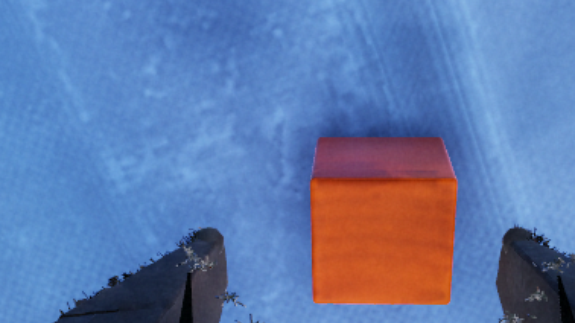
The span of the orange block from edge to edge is 25 millimeters.
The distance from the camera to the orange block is 132 millimeters.
